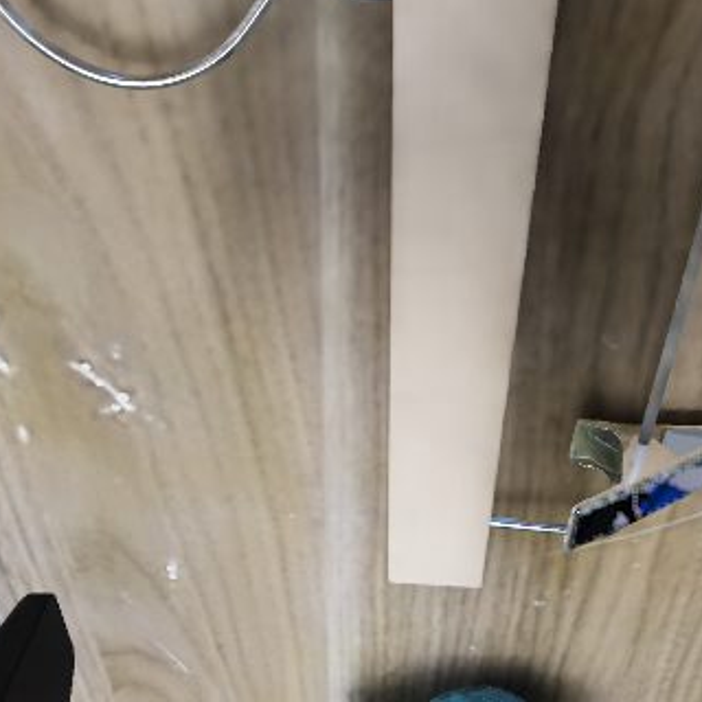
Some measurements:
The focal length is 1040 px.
Taken left-right from the claw, the spot at pixel (349, 18) is located 14 mm to the left.
The z-distance from the camera to the hanger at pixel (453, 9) is 174 mm.
